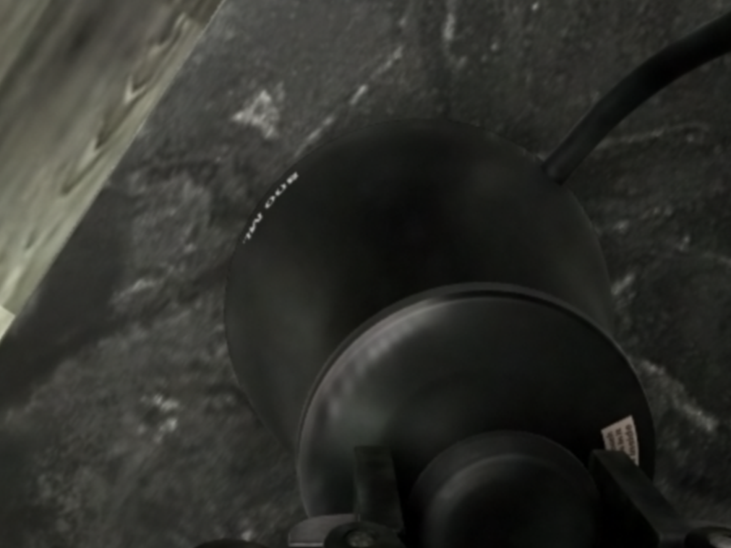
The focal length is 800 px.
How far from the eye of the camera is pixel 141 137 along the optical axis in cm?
32.0

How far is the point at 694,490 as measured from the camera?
36.0 centimetres

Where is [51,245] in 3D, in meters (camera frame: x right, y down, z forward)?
(-0.469, -0.042, 1.182)

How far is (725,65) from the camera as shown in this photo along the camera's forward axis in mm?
325

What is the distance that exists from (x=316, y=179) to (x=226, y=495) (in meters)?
0.158

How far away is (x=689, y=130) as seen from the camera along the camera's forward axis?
0.330 meters

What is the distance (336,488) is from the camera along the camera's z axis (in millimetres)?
172

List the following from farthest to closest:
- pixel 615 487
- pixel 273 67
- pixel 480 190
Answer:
pixel 273 67 → pixel 480 190 → pixel 615 487

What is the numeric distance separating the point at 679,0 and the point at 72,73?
99.6cm

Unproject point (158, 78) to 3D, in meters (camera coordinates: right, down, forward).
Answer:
(-0.296, -0.277, 1.145)

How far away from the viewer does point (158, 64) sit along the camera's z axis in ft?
3.744

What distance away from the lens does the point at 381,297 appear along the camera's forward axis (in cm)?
18.8

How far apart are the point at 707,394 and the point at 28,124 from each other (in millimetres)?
1053

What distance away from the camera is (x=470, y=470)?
143 mm

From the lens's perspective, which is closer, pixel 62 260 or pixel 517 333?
pixel 517 333

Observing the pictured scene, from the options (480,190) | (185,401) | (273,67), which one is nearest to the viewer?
(480,190)

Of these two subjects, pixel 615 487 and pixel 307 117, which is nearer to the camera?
pixel 615 487

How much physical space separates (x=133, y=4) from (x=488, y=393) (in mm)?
1094

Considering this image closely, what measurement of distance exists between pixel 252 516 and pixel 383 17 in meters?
0.220

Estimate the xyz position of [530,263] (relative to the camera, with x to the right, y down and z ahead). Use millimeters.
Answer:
(41, -3, 202)

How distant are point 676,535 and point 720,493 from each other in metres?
0.261

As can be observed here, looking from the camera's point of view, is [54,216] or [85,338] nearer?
[85,338]

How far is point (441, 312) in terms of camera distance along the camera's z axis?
16.7cm
